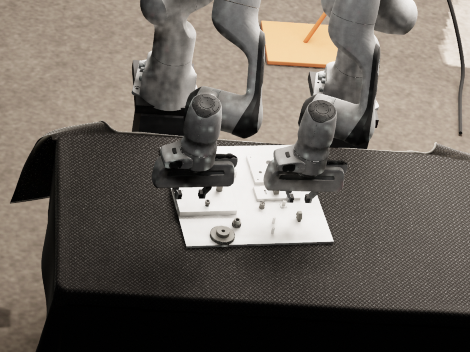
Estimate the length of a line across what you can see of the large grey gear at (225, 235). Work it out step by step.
Physical size ≈ 6.5 cm
Endpoints: (209, 235), (235, 235)
Size in pixels = 235 − 209 = 26 px
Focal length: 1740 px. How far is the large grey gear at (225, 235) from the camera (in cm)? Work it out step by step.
Distance from the camera = focal length × physical size ÷ size in pixels = 1740 × 6.5 ÷ 26 = 435.0 cm
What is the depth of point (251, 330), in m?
4.274
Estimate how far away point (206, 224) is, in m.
4.398
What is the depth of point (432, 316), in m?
4.274
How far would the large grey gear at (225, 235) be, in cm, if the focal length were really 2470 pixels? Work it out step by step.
Distance from the camera = focal length × physical size ÷ size in pixels = 2470 × 6.5 ÷ 26 = 617.5 cm
